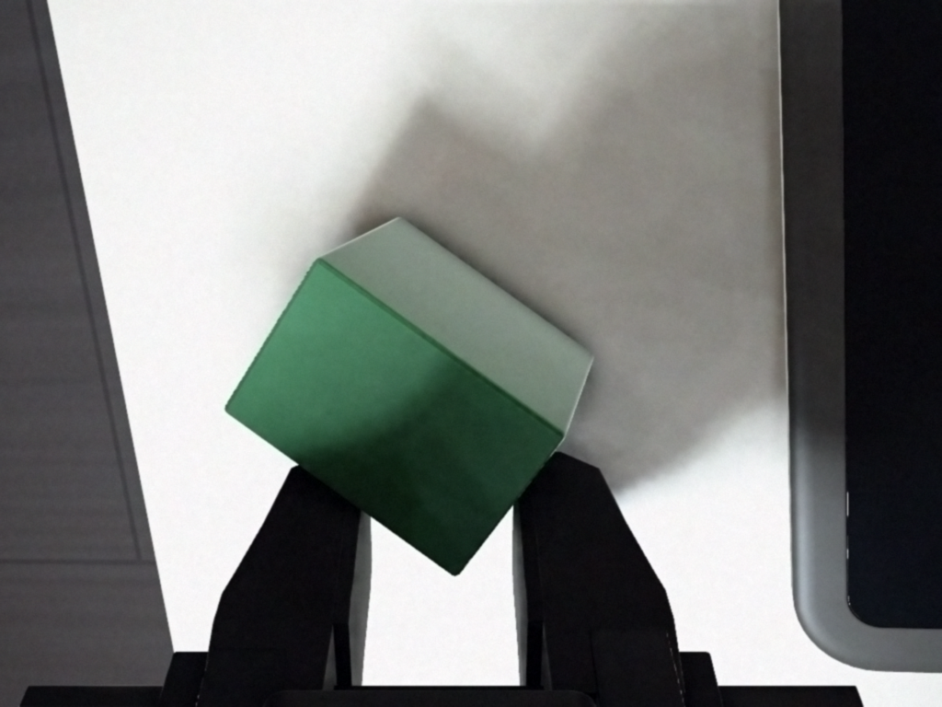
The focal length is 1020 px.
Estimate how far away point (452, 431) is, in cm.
12.9
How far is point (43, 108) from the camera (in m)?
0.776
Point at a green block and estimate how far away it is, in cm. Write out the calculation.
Position in the image: (384, 313)
Endpoints: (290, 298), (537, 474)
Size in pixels = sqrt((537 - 290)^2 + (474 - 298)^2) = 303 px
Actual size ≈ 3.8 cm
Distance = focal length * actual size / size in pixels = 1020 * 3.8 / 303 = 12.8 cm
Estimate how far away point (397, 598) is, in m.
0.181
